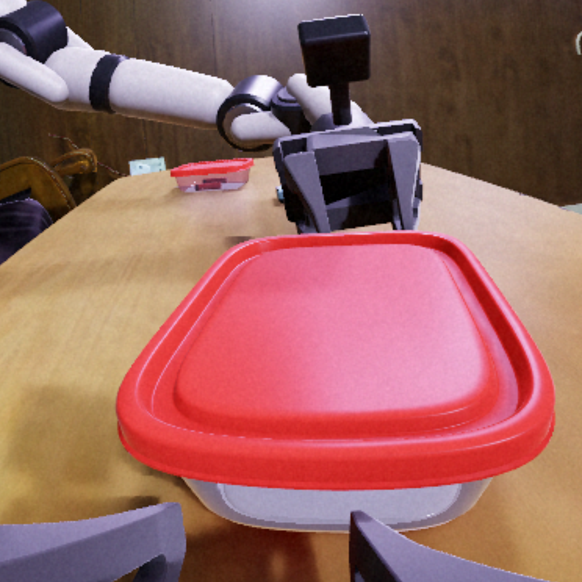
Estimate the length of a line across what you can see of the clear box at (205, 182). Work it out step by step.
Actual size ≈ 11.2 cm
Edges: (178, 186), (248, 177)
Size in the image = √((248 − 178)² + (186 − 177)²) = 71 px
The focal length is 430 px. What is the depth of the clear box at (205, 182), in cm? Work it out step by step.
Depth = focal length × actual size / size in the image = 430 × 11.2 / 71 = 67.8 cm
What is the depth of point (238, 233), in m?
0.415
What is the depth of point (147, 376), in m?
0.111
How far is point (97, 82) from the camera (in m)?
0.371
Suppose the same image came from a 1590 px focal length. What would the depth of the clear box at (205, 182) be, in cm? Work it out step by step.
Depth = focal length × actual size / size in the image = 1590 × 11.2 / 71 = 250.8 cm
